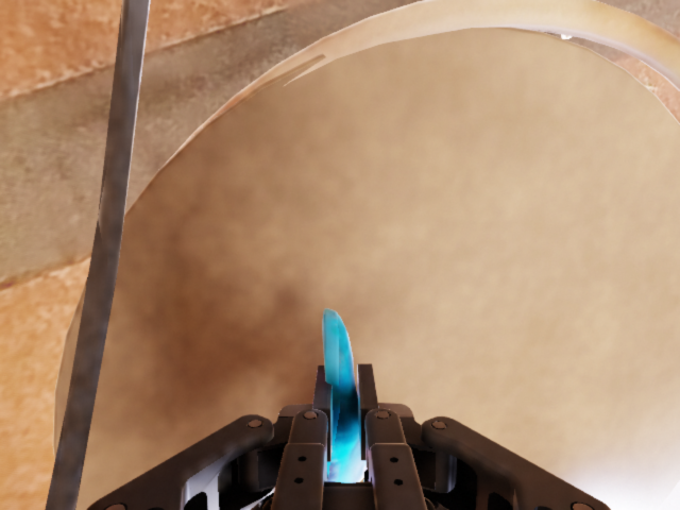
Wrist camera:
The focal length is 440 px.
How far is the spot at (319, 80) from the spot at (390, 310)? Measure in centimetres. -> about 13.2 centimetres
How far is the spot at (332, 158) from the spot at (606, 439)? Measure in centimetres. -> about 28.8 centimetres
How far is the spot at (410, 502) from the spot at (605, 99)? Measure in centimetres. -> about 24.5 centimetres
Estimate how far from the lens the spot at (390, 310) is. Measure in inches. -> about 10.2 inches
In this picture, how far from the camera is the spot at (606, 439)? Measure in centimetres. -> about 32.2 centimetres
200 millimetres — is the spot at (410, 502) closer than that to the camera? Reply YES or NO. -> YES
